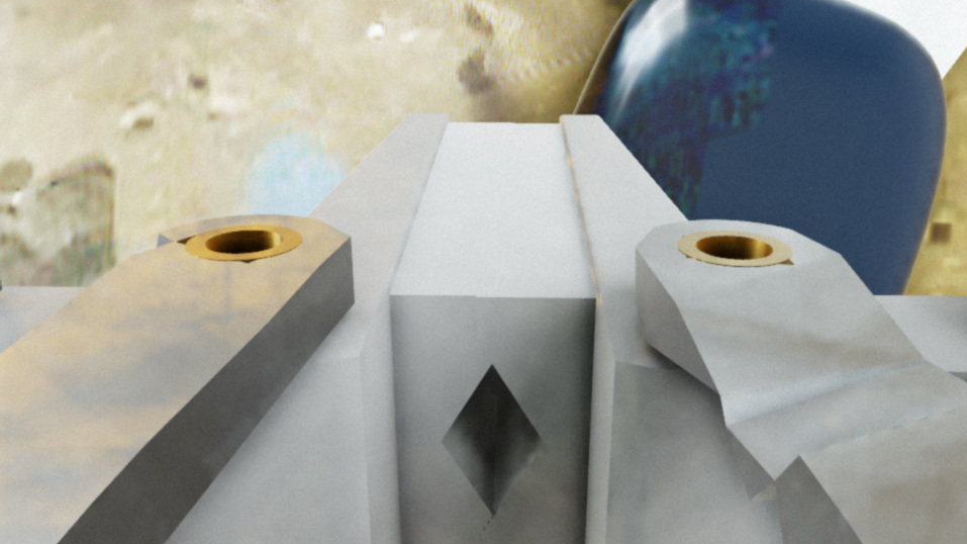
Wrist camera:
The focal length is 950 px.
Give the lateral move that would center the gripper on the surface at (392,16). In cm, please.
2.1 cm left
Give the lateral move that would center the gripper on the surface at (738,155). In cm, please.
3.5 cm right
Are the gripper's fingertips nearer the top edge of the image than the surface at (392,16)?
no
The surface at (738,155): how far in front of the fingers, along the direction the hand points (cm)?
3.3 cm
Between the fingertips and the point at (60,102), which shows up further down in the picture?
the fingertips
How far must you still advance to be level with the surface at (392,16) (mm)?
76 mm
